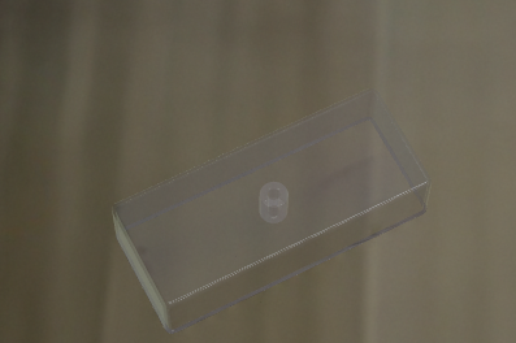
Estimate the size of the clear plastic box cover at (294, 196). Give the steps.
True size ≈ 9.4 cm
Edge pixels: (135, 273), (409, 141)
Apparent size = √((409 − 135)² + (273 − 141)²) = 304 px
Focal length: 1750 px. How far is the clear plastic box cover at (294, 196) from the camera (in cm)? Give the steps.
Depth = focal length × true size ÷ apparent size = 1750 × 9.4 ÷ 304 = 54.1 cm
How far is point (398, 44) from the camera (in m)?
0.585
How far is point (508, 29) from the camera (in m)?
0.591
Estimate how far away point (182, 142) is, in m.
0.564
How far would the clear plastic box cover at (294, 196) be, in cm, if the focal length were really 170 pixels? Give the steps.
Depth = focal length × true size ÷ apparent size = 170 × 9.4 ÷ 304 = 5.3 cm
